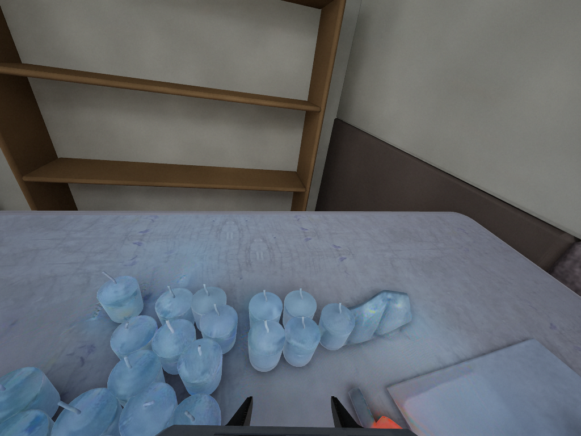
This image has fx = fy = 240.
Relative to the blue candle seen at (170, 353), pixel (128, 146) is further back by 117 cm.
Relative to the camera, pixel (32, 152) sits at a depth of 116 cm.
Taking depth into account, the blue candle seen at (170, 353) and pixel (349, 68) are 156 cm apart.
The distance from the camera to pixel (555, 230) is 47 cm.
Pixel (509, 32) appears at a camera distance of 56 cm.
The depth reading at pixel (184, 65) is 123 cm.
